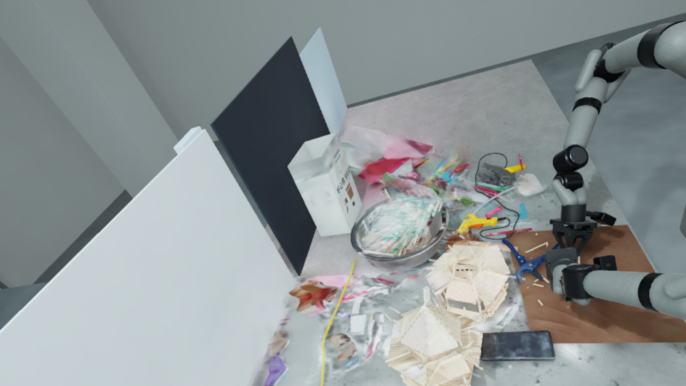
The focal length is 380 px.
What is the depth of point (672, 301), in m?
0.58
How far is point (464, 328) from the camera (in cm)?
90.4
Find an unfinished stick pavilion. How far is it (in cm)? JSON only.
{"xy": [488, 291], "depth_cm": 97.8}
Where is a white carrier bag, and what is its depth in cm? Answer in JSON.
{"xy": [329, 177], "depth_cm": 138.4}
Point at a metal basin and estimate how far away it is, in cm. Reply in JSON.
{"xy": [367, 219], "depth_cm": 141.1}
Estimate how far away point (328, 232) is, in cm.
154.8
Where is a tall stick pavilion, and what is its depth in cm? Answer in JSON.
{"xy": [444, 343], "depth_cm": 81.8}
